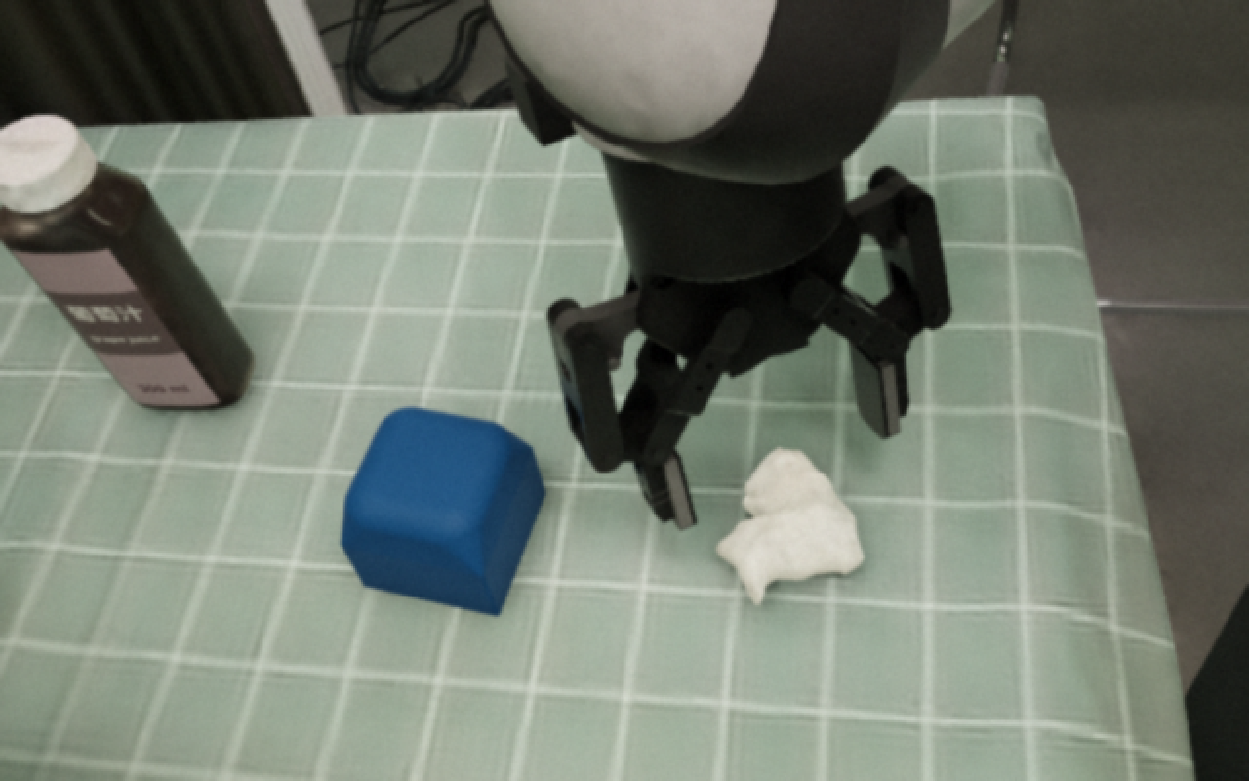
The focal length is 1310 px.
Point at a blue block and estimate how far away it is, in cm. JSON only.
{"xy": [442, 514], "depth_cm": 51.2}
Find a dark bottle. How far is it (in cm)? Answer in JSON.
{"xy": [94, 264], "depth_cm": 54.1}
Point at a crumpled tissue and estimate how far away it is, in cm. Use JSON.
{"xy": [787, 493], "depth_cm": 54.4}
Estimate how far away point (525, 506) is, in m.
0.559
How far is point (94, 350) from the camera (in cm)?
59.6
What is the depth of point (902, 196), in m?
0.449
